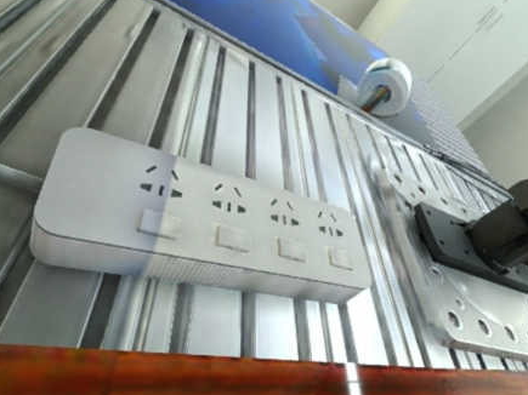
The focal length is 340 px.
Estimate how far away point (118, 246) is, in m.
0.16
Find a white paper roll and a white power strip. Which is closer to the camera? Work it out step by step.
White paper roll: at (397, 74), depth ≈ 70.3 cm
White power strip: at (289, 233), depth ≈ 23.2 cm
Comparison: 23.2 < 70.3
Closer: white power strip
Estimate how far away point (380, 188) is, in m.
0.42
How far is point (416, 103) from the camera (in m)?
1.22
